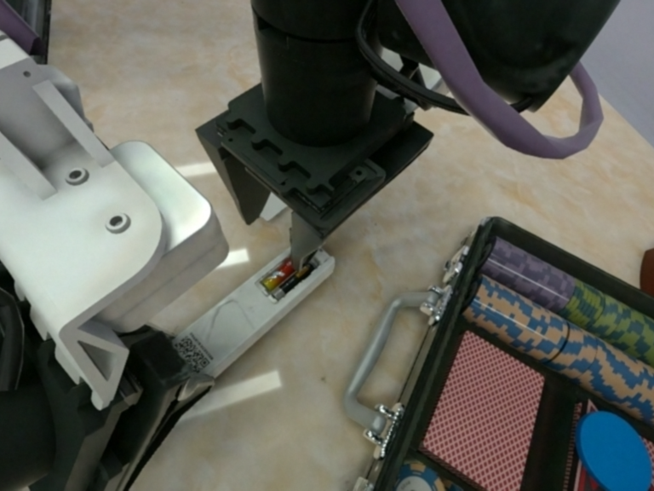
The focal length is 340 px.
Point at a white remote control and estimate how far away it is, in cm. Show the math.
Position in the image: (230, 320)
Edge pixels: (240, 285), (272, 326)
Apparent span = √((272 - 240)² + (326 - 285)²) = 52 px
True span ≈ 3.8 cm
Depth = focal length × true span / apparent span = 340 × 3.8 / 52 = 24.8 cm
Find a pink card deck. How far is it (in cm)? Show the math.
Position in the image: (461, 423)
Edge pixels: (464, 480), (509, 355)
Apparent span = √((509 - 464)² + (480 - 355)²) = 133 px
True span ≈ 9.0 cm
Depth = focal length × true span / apparent span = 340 × 9.0 / 133 = 23.0 cm
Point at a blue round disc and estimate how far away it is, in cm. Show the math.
Position in the image: (615, 470)
Edge pixels: (576, 450), (647, 450)
Apparent span = 647 - 576 = 71 px
True span ≈ 5.0 cm
Depth = focal length × true span / apparent span = 340 × 5.0 / 71 = 23.9 cm
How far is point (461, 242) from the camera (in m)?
0.315
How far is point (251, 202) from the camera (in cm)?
24.3
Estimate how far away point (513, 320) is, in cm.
24.7
